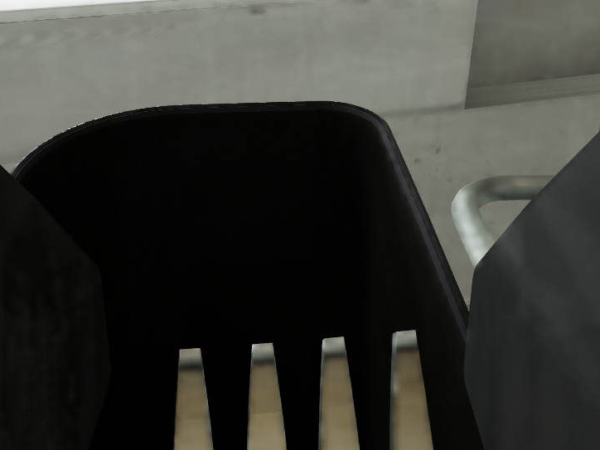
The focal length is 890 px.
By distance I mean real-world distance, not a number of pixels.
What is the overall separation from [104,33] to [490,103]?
167 mm

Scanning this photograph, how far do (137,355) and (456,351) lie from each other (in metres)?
0.08

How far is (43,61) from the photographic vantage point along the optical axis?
305 millimetres

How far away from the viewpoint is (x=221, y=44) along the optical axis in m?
0.32

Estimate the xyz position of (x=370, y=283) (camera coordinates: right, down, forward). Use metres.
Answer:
(0.013, 0.010, 0.159)

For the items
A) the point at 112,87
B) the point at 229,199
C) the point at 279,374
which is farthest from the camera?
the point at 112,87

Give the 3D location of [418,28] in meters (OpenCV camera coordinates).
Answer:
(0.046, -0.077, 0.347)

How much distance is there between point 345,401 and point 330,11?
0.28 metres

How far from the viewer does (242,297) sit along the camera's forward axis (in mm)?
169

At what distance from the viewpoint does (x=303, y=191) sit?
0.16m

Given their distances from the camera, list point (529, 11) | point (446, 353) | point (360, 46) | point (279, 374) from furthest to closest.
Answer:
point (529, 11) > point (360, 46) > point (279, 374) > point (446, 353)

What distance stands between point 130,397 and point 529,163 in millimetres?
271

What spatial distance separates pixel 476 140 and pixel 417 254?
0.889ft

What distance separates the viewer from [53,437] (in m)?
0.06

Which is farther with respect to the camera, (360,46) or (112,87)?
(360,46)

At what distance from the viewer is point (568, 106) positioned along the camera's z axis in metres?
0.39

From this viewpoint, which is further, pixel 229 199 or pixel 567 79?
pixel 567 79

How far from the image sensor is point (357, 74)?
34.8cm

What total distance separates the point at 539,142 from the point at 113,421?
0.28 metres

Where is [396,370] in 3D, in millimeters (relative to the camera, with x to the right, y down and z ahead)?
(8, 12, 70)

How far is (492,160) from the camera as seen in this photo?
391 mm

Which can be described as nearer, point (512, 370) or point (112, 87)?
point (512, 370)

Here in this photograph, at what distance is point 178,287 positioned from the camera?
166 millimetres
